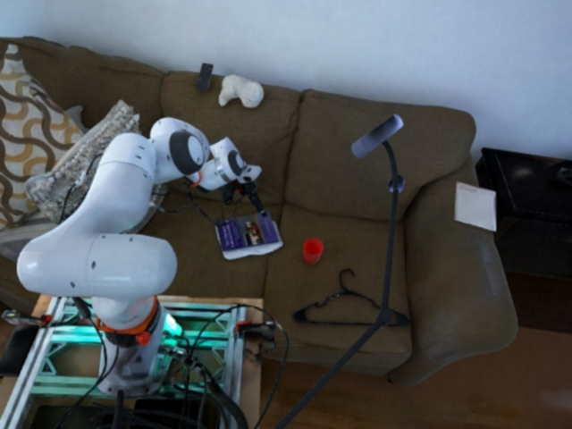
- what is the distance from camera to the book at (244,231) minus the distance to the black clothes hanger at (297,315)
(A) 0.3 m (B) 0.9 m (C) 0.2 m (D) 0.5 m
- (C)
- Tell me how far into the scene the black remote at (204,75) sits, measured from the camera.
(A) 2.4 m (B) 1.4 m
- (B)
- Depth to the red cup at (312,251), please.
(A) 2.6 m (B) 1.4 m (C) 0.8 m (D) 4.8 m
- (B)
